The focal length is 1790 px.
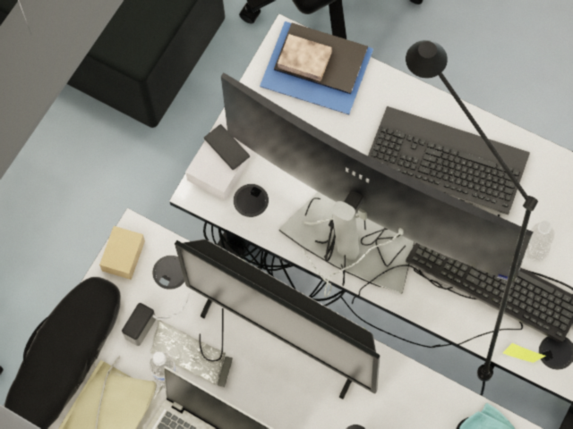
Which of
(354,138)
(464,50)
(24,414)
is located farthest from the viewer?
(464,50)

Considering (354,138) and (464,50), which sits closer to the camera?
(354,138)

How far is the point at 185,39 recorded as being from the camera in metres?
5.375

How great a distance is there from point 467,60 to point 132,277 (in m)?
1.553

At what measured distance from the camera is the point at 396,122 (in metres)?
4.675

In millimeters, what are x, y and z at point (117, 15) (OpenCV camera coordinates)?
(-497, -586, 5263)

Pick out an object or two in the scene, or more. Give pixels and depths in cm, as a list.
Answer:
- small box (316, 54): 470.4 cm
- padded mailer (132, 406): 436.1 cm
- black monitor (349, 349): 416.8 cm
- blue folder (316, 93): 471.1 cm
- white box (222, 178): 457.7 cm
- charger (145, 321): 444.9 cm

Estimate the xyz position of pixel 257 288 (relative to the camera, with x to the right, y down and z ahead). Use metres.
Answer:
(-0.068, 0.172, 4.154)

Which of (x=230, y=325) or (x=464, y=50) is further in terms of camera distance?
(x=464, y=50)

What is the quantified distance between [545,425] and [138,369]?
53.28 inches

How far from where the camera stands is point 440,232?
424.3 centimetres

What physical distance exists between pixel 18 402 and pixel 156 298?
0.441m

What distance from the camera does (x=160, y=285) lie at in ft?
14.948

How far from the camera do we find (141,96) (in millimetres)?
5307

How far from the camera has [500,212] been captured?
15.042ft

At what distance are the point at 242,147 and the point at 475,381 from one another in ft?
3.769

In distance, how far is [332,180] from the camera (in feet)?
14.075

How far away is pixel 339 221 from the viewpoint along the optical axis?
4220mm
